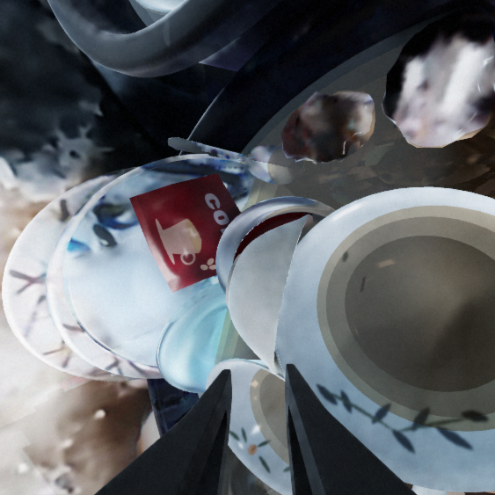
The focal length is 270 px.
<question>how much further does the gripper need to advance to be level with the spoon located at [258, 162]
Measure in mm.</question>
<answer>135 mm</answer>
<question>How much should the hand move in the plane normal to the approach direction to point right at the red sachet? Measure in mm.</question>
<answer>Left 48 mm; up 43 mm</answer>
<question>What depth does the camera see the red sachet at? Measure in mm.</question>
<answer>200 mm</answer>
<question>Along the gripper's forward direction, how far do the fingertips have left to the bowl located at [259, 300]? Measure in mm.</question>
<answer>40 mm</answer>
<question>How far away does the surface at [392, 15] sit from the point where this was shot? Measure in mm.</question>
<answer>124 mm</answer>
<question>How far from the tips of my gripper is the surface at [90, 352]? Measure in mm.</question>
<answer>209 mm</answer>
<question>Project the fingertip-to-surface at [476, 37] vector onto the approach axis: how long is it? Measure in mm.</question>
<answer>55 mm</answer>
